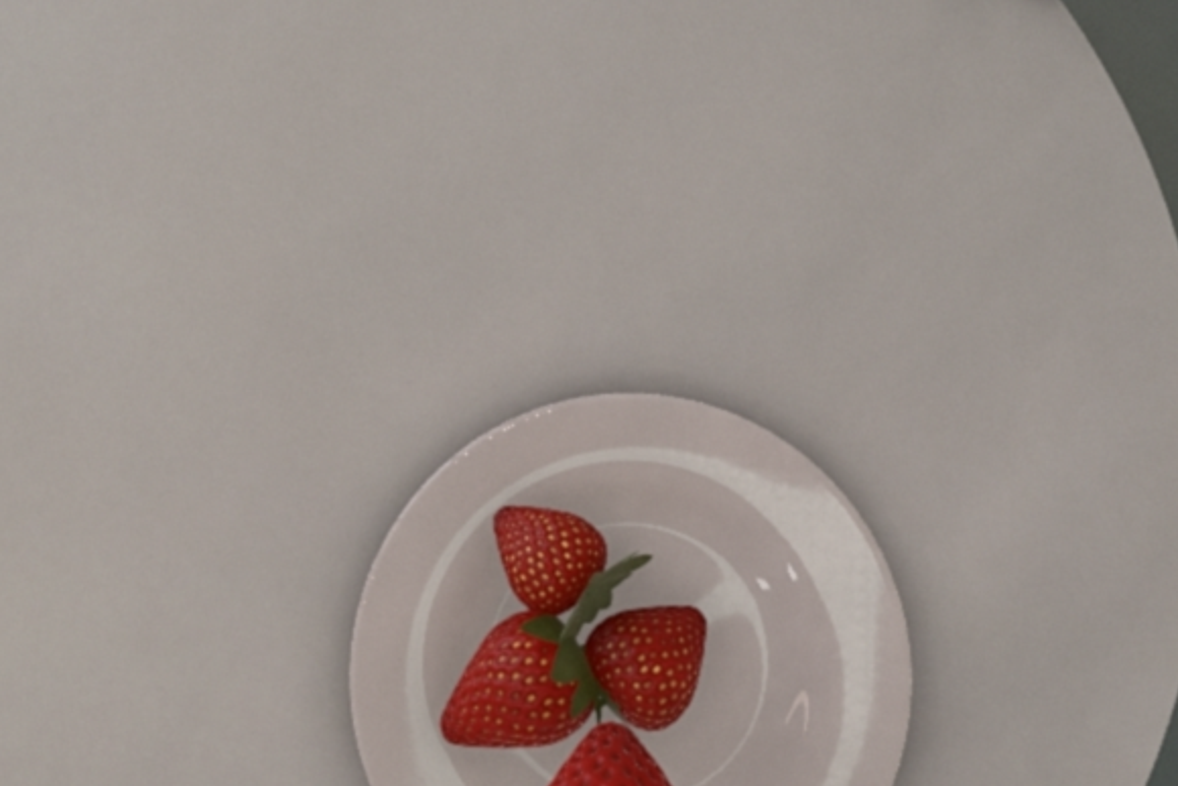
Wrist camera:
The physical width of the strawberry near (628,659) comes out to 2.8 centimetres.
